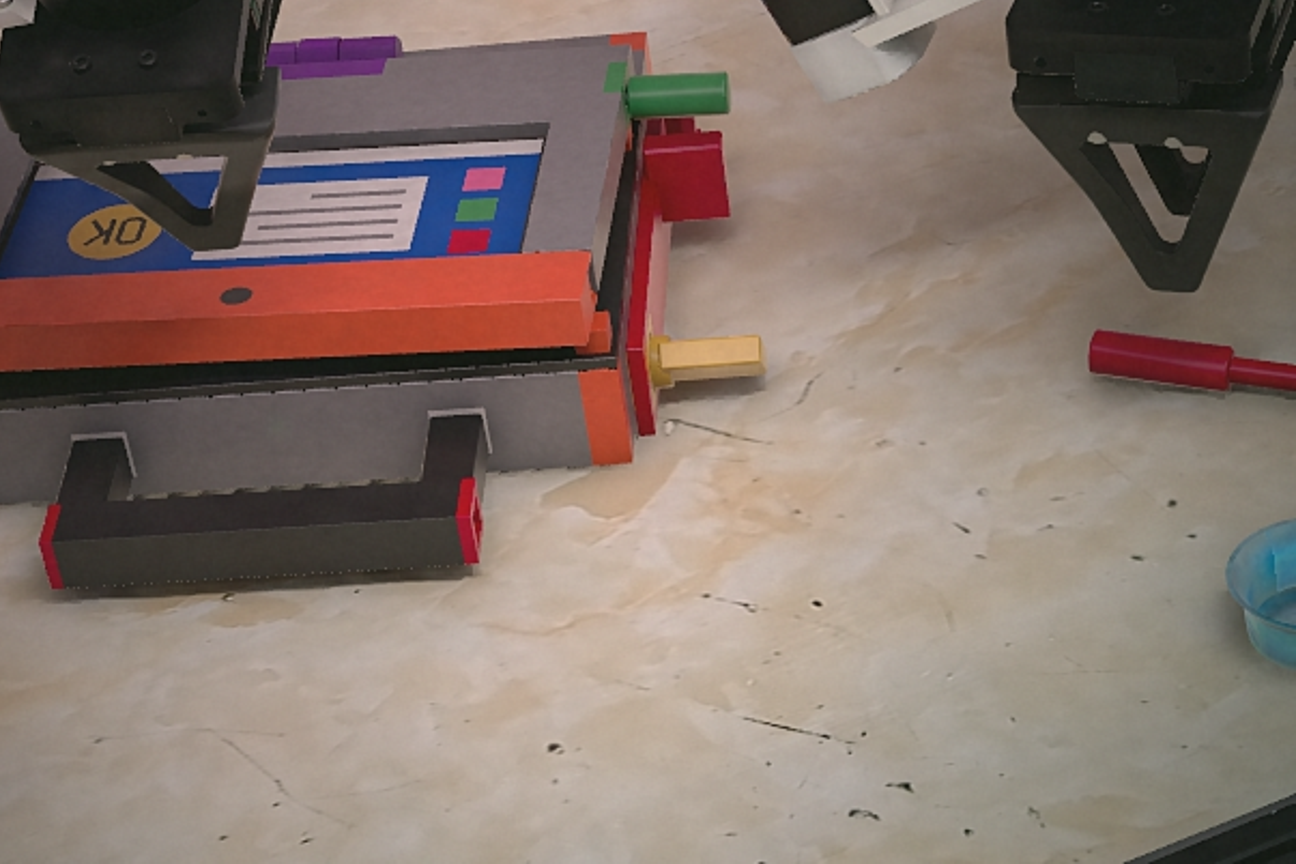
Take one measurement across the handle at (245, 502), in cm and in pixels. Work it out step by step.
Physical size ≈ 13.0 cm
Edges: (47, 514), (483, 488)
Apparent size = √((483 − 47)² + (514 − 488)²) = 437 px
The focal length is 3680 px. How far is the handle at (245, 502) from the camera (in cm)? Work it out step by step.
Depth = focal length × physical size ÷ apparent size = 3680 × 13.0 ÷ 437 = 109.5 cm
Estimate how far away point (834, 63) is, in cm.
104.2
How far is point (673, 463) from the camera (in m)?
1.102
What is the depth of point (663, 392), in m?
1.132
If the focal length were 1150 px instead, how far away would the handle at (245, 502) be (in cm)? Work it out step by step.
Depth = focal length × physical size ÷ apparent size = 1150 × 13.0 ÷ 437 = 34.2 cm
